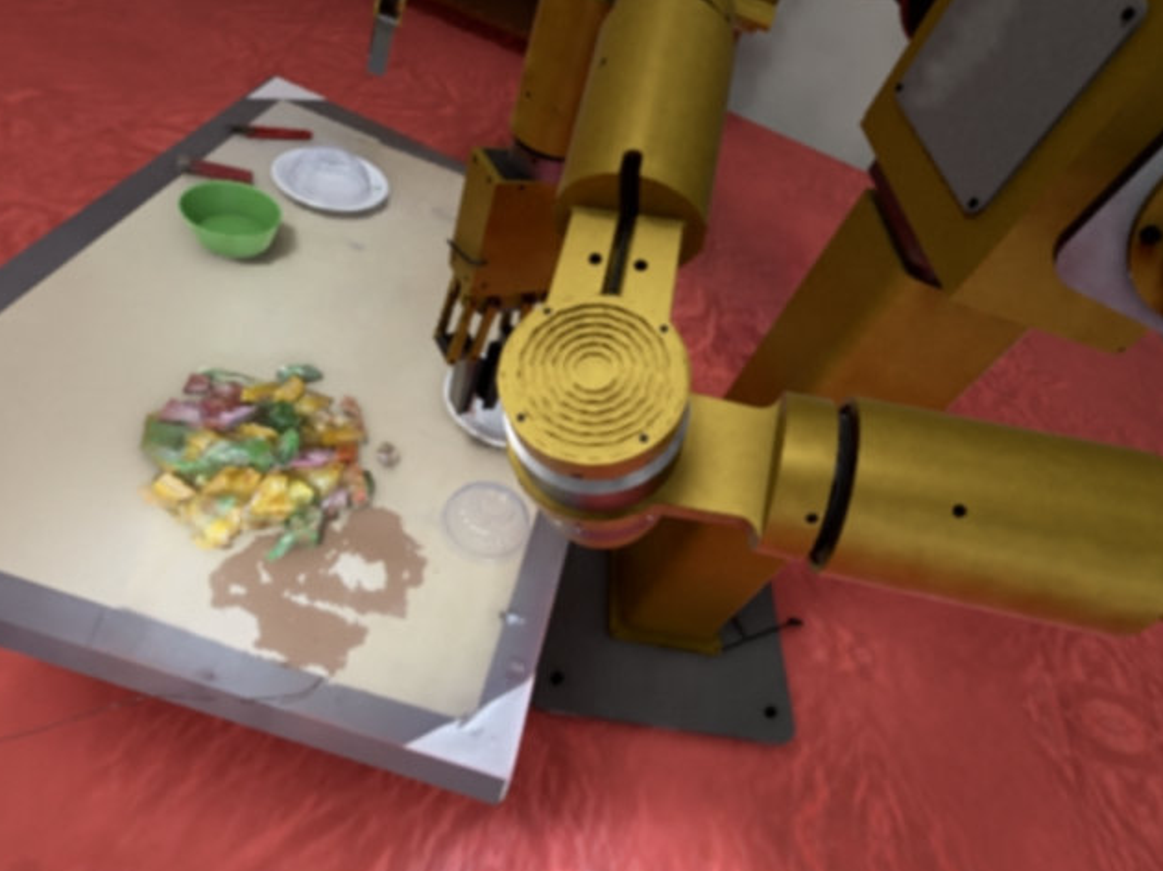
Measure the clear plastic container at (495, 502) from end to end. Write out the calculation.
Actual span ≈ 7.8 cm
Edge pixels: (439, 524), (529, 524)
Apparent span = 529 - 439 = 90 px
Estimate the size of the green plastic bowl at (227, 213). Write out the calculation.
Actual span ≈ 9.7 cm
Edge pixels: (179, 206), (276, 230)
Apparent span = sqrt((276 - 179)^2 + (230 - 206)^2) = 100 px
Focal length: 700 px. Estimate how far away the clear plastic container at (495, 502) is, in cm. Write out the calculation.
Depth = focal length * actual span / apparent span = 700 * 7.8 / 90 = 60.7 cm
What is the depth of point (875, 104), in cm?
72.3
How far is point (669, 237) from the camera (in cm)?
28.9
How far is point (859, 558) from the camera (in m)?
0.288
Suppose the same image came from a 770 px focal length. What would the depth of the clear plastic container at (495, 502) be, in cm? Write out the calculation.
Depth = focal length * actual span / apparent span = 770 * 7.8 / 90 = 66.7 cm
